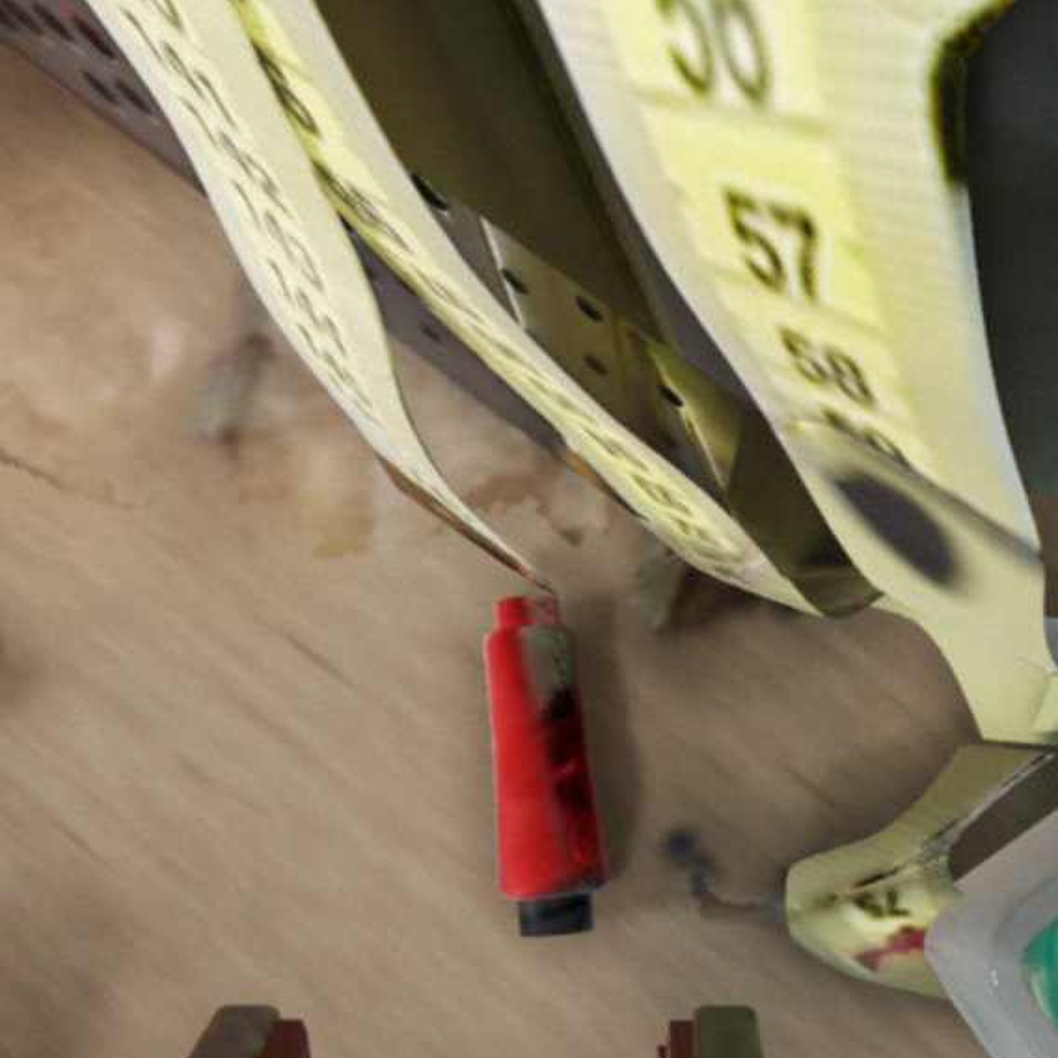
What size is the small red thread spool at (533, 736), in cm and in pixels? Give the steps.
True size ~ 5.1 cm
Opposite edges: (515, 596), (560, 934)
Size in the image = sqrt((560 - 515)**2 + (934 - 596)**2) = 341 px
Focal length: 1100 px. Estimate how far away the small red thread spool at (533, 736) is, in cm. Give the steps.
Distance = focal length * true size / size in the image = 1100 * 5.1 / 341 = 16.5 cm
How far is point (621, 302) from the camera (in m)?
0.082
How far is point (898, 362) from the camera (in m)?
0.053
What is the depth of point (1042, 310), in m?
0.056
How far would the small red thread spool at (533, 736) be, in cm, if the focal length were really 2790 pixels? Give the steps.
Distance = focal length * true size / size in the image = 2790 * 5.1 / 341 = 41.7 cm
